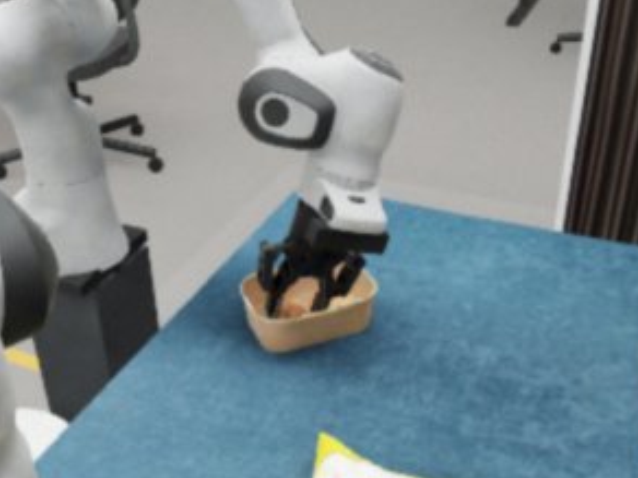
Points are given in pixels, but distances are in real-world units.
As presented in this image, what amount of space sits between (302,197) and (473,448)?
0.335 metres

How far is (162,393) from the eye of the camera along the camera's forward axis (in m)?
0.987

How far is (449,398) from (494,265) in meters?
0.302

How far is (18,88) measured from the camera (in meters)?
0.998

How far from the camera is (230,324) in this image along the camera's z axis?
1105mm

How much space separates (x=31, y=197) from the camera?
1152mm

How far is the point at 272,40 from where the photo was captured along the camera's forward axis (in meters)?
1.004

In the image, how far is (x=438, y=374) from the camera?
1.015 m

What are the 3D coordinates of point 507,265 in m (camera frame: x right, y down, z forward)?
(0.272, 0.038, 1.221)

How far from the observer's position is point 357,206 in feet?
3.039

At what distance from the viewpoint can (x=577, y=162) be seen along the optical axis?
1.409 m

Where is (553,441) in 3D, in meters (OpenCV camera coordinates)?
(0.253, 0.220, 0.918)

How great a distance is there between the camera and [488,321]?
3.623 ft

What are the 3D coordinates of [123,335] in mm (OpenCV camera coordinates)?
(-301, 148, 1265)
